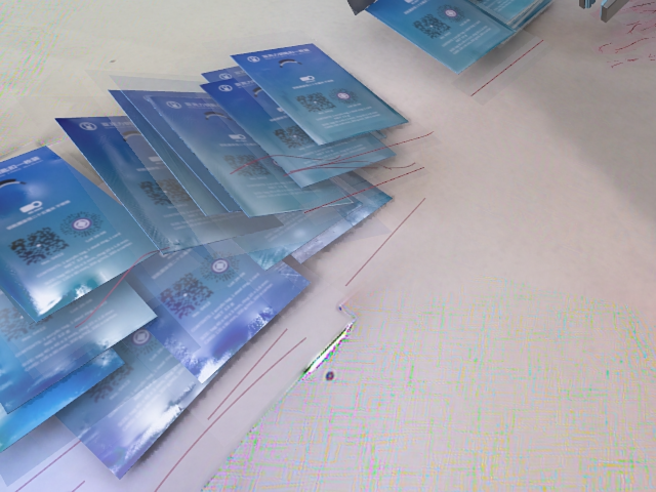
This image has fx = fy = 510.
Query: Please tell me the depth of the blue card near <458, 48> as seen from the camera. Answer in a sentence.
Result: The scene depth at the blue card near <458, 48> is 15.4 in.
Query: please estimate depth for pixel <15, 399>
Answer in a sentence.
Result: The z-distance from the camera to pixel <15, 399> is 9.5 in.
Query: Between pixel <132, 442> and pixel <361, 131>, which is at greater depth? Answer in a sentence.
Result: Of pixel <132, 442> and pixel <361, 131>, the camera is farther from pixel <361, 131>.
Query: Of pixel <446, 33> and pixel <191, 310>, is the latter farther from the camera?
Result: no
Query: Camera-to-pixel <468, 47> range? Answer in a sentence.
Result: Pixel <468, 47> sits 15.5 in from the camera.
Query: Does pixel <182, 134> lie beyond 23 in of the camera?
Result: no
